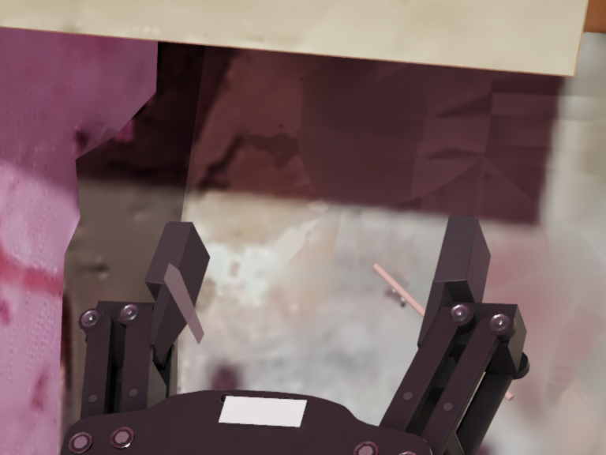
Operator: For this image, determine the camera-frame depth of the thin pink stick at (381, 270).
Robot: 84.5 centimetres
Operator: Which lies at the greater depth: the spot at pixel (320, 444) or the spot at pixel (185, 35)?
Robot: the spot at pixel (185, 35)
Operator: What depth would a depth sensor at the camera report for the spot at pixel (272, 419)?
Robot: 54.5 centimetres
